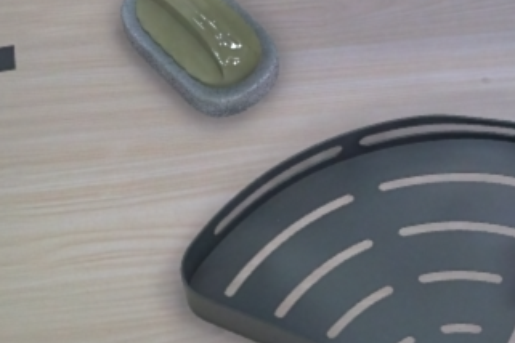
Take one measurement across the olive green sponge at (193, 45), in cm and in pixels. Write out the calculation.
Physical size ~ 8.1 cm
Endpoints: (162, 77), (237, 2)
Size in pixels = sqrt((237 - 162)**2 + (77 - 2)**2) = 106 px
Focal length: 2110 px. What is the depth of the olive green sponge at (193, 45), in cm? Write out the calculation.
Depth = focal length * physical size / size in pixels = 2110 * 8.1 / 106 = 161.2 cm
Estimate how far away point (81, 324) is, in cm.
149.0
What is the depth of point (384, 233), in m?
1.506
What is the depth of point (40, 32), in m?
1.632
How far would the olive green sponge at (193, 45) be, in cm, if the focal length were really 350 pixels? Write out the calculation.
Depth = focal length * physical size / size in pixels = 350 * 8.1 / 106 = 26.7 cm
